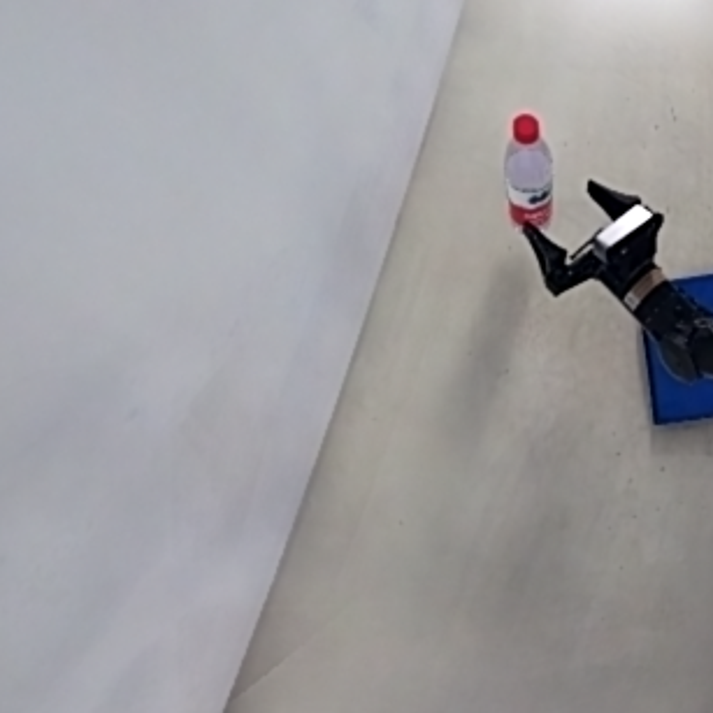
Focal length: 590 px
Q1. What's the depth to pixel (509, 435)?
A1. Its depth is about 73.9 cm.

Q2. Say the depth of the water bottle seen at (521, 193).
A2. The depth is 68.4 cm.

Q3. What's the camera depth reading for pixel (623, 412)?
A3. Looks like 70.3 cm.

